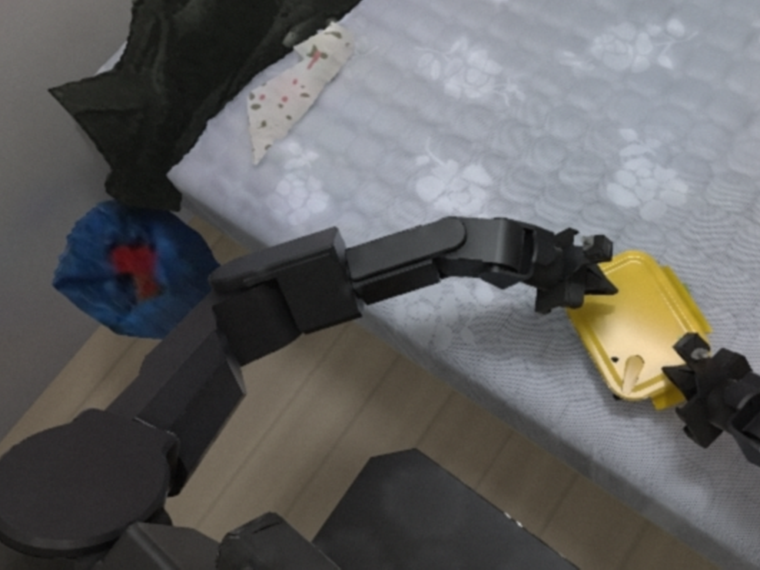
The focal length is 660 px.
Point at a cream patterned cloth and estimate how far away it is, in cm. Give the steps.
Position in the image: (322, 59)
Endpoints: (249, 134), (347, 29)
Span in pixels = sqrt((347 - 249)^2 + (134 - 29)^2) = 144 px
True span ≈ 27.8 cm
Distance = focal length * true span / span in pixels = 660 * 27.8 / 144 = 127.4 cm
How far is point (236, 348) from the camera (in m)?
0.788
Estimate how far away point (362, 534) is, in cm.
117.2
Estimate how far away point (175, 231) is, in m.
1.440
